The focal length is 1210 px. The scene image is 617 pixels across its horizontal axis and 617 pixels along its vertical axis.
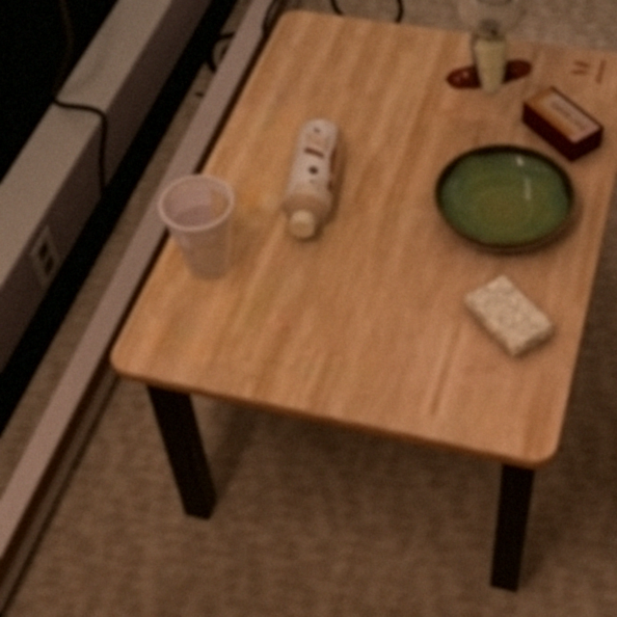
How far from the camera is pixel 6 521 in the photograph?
1.883 meters

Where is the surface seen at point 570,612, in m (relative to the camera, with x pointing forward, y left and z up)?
(1.849, -0.402, -0.467)

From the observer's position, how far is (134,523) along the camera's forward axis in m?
1.999

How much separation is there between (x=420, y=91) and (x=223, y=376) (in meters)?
0.624

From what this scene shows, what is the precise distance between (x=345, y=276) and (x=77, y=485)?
2.165ft

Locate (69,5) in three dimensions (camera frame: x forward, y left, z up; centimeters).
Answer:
(233.0, 46.1, 58.6)

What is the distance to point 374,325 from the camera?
165.3 cm

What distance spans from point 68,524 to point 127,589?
16.3 centimetres

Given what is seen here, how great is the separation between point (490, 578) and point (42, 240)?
97.9 cm

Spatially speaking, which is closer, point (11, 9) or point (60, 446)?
point (60, 446)

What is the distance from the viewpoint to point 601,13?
2.736m

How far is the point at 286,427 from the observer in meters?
2.096

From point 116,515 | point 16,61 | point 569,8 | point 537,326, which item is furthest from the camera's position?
point 569,8

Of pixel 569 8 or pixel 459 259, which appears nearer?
pixel 459 259

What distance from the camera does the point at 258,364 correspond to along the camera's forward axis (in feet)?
5.331

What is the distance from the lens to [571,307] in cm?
164.9

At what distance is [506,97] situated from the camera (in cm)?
192.0
